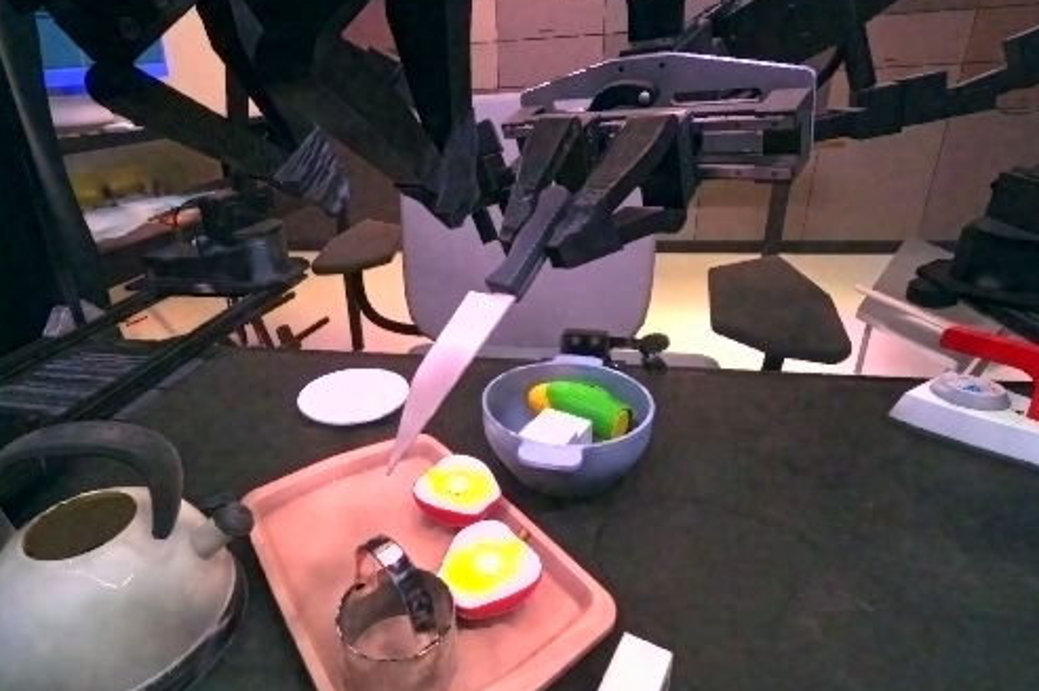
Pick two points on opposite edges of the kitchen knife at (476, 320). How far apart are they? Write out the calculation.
Real span ≈ 12.1 cm
Opposite edges: (398, 428), (570, 192)
Apparent span = √((570 - 398)² + (428 - 192)²) = 292 px
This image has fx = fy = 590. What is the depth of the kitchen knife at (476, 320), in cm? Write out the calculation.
Depth = focal length · real span / apparent span = 590 · 12.1 / 292 = 24.4 cm
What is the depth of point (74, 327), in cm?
70.3
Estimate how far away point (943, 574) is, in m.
0.330
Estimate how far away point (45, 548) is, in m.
0.343
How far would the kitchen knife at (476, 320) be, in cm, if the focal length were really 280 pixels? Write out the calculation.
Depth = focal length · real span / apparent span = 280 · 12.1 / 292 = 11.6 cm
